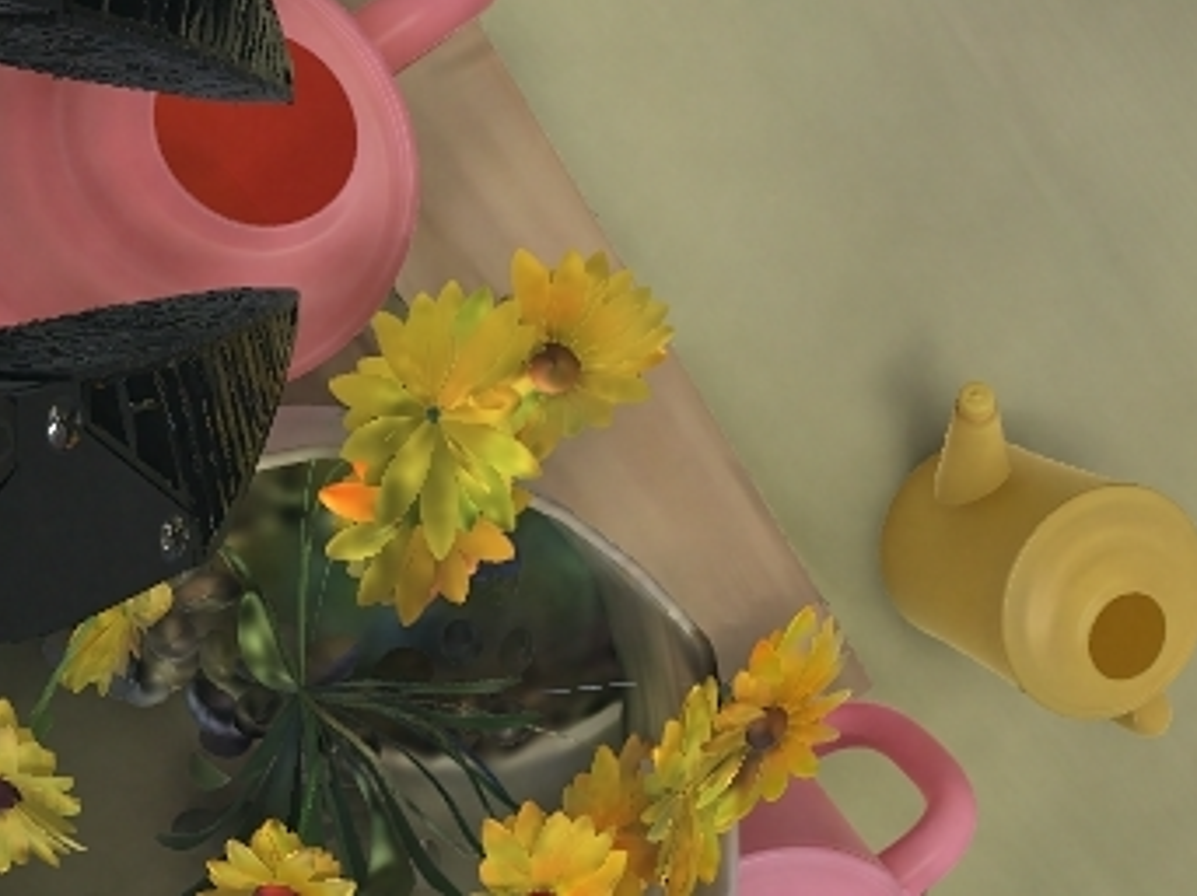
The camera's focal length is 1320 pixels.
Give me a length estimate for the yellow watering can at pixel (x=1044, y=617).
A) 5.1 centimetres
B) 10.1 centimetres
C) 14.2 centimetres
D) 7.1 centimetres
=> C)
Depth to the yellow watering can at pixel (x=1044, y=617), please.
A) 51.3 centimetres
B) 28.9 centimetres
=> A)
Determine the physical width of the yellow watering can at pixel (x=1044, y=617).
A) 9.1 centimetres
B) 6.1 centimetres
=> A)
